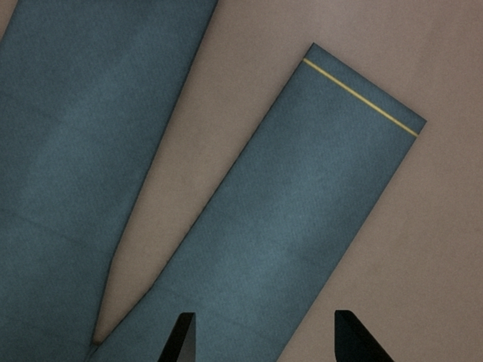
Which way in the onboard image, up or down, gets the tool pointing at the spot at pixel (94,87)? Camera frame says up.
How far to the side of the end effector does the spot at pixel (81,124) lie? Something like 13.2 cm left.
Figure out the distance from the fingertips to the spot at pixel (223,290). 10.4 cm, roughly.
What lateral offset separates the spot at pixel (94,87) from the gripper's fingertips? I'd say 12.0 cm left.
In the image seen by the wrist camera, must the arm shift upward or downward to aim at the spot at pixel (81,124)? Go up.
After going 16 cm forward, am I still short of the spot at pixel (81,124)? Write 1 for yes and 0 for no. 0
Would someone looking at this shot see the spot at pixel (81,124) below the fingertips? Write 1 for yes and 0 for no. 0.
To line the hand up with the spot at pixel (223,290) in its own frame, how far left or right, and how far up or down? Shift 2.5 cm left and 3.4 cm down.
